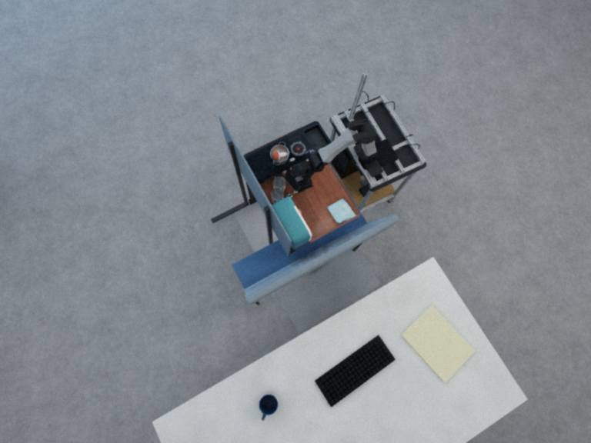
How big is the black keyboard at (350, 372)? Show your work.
Physical span ~ 35.6 cm
Endpoints: (323, 393), (387, 347)
Span in the image = sqrt((387 - 323)**2 + (393 - 347)**2) = 79 px
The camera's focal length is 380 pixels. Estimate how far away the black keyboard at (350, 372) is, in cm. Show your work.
Distance from the camera = focal length * physical span / span in the image = 380 * 35.6 / 79 = 171.2 cm
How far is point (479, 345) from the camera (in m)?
1.778
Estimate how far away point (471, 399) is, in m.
1.711
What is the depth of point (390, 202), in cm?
264.6
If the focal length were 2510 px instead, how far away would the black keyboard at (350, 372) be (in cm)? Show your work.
Distance from the camera = focal length * physical span / span in the image = 2510 * 35.6 / 79 = 1131.1 cm
